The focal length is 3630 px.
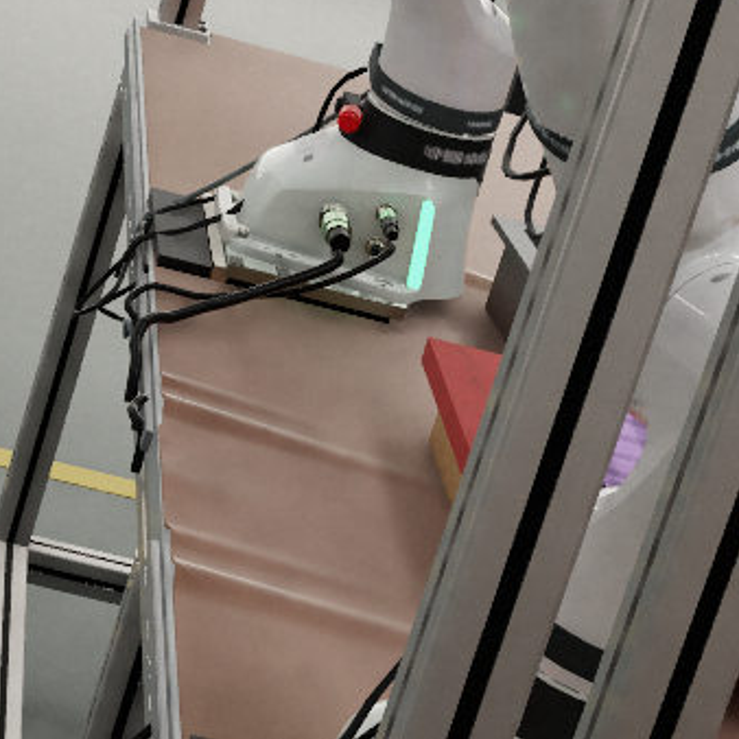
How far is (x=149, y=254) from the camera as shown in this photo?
2977mm

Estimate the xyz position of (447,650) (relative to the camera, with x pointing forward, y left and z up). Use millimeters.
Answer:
(1261, -27, -98)

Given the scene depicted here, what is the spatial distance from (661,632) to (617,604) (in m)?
0.684

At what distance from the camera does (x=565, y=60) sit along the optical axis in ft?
5.903

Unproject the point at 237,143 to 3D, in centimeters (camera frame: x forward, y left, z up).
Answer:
(333.4, 12.1, 20.8)

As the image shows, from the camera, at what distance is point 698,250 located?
6.166 ft

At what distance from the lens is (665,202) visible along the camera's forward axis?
1.208 metres

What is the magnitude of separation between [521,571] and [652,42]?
0.194 metres

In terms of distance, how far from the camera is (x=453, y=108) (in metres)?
2.958

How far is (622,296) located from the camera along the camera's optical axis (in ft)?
3.998

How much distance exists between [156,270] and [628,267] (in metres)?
1.739

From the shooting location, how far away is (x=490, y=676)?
1266mm

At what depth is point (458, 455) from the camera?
2570 millimetres

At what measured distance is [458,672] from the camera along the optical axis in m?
1.265

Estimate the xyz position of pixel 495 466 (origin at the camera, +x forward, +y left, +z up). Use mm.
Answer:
(1238, -43, -33)
